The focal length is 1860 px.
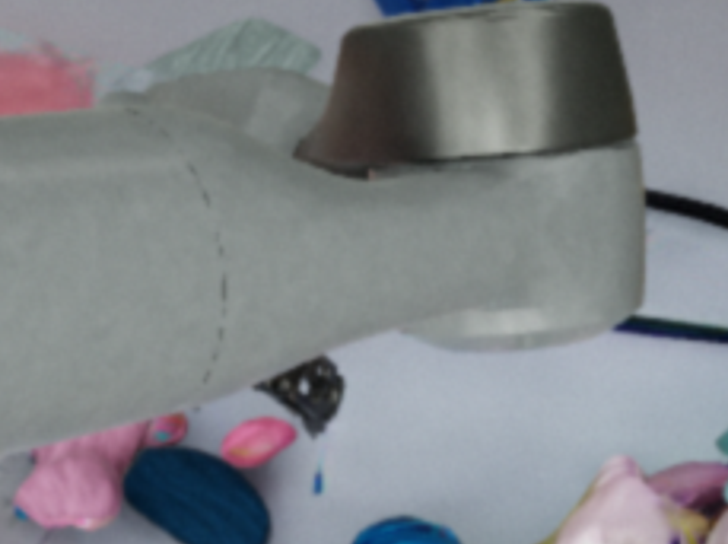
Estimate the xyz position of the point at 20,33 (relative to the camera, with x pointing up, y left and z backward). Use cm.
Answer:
(21.2, 30.6, -168.6)

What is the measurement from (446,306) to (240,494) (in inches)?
26.99

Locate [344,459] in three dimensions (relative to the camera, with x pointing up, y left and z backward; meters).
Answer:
(-0.130, 0.013, -1.284)

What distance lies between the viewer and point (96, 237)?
18.39 inches

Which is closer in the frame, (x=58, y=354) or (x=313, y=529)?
(x=58, y=354)

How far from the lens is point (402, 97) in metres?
0.601

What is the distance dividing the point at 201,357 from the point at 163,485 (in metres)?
0.751

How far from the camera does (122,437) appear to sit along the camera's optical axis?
126.6 centimetres

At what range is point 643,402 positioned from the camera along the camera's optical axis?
1.332 metres

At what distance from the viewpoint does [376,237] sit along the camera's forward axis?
0.530 m

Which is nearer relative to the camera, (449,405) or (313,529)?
(313,529)

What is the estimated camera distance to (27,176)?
1.522 ft

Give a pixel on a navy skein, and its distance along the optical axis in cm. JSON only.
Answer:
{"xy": [166, 497], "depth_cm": 122.7}

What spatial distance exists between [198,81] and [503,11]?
0.263 metres

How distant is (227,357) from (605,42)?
7.11 inches

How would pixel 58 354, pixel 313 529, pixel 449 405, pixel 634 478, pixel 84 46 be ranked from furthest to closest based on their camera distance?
pixel 84 46, pixel 449 405, pixel 313 529, pixel 634 478, pixel 58 354

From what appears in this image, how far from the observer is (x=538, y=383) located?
4.415ft

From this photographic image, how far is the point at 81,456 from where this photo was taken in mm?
1225
